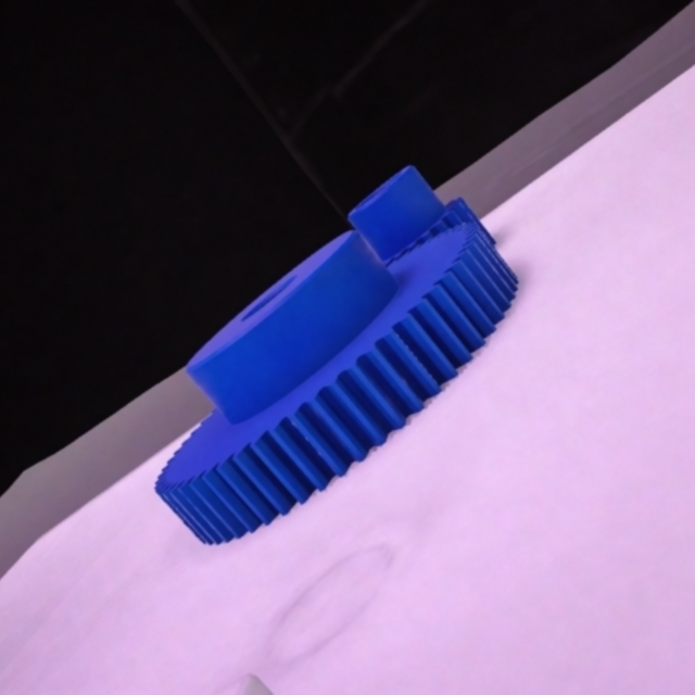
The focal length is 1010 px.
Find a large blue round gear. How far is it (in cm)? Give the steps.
Location: (282, 382)
Opposite edges: (163, 501), (484, 234)
Span in pixels = √((484 − 163)² + (501 − 234)²) = 418 px
Real span ≈ 5.7 cm
Distance = focal length × real span / span in pixels = 1010 × 5.7 / 418 = 13.8 cm
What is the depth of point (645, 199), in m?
0.139
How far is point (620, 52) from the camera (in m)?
0.704
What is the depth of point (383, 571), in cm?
9.2
